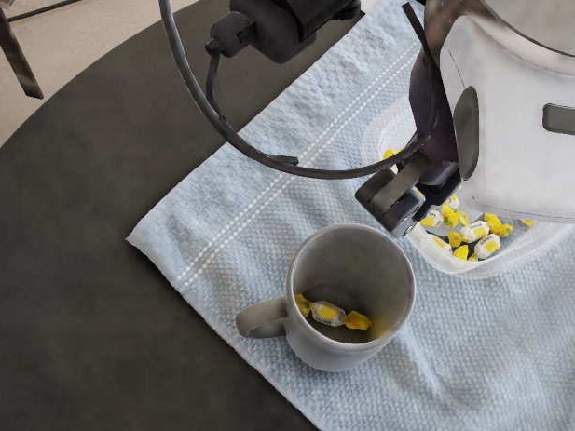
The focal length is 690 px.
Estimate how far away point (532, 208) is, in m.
0.238
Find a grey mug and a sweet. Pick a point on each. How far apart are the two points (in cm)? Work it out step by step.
Grey mug: at (375, 282), depth ≈ 53.1 cm
Sweet: at (480, 249), depth ≈ 59.4 cm
Offset in the image plane ≈ 9.7 cm
Depth offset = 59.4 - 53.1 = 6.3 cm
Distance = √(offset in the image plane² + depth offset²) = √(9.7² + 6.3²) = 11.6 cm
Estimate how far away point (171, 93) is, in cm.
62.5
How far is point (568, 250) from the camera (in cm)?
62.1
